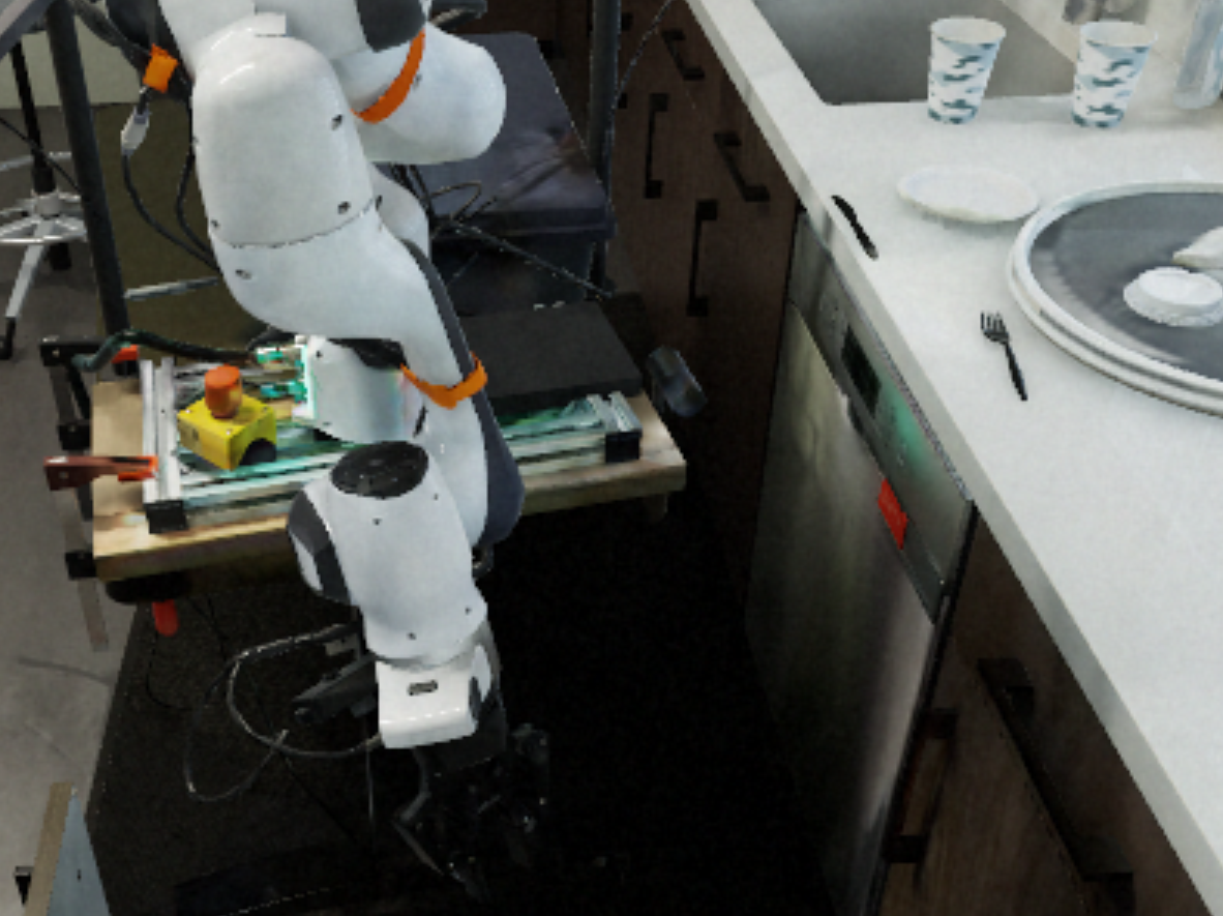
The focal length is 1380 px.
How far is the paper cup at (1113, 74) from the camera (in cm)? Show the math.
Physical size ~ 13.2 cm
Edges: (1107, 126), (1120, 21)
Size in the image = sqrt((1120 - 1107)**2 + (126 - 21)**2) = 106 px
Distance from the camera = focal length * physical size / size in the image = 1380 * 13.2 / 106 = 171.8 cm
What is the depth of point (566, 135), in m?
1.72
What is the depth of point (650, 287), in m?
2.87
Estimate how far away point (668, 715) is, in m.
2.12
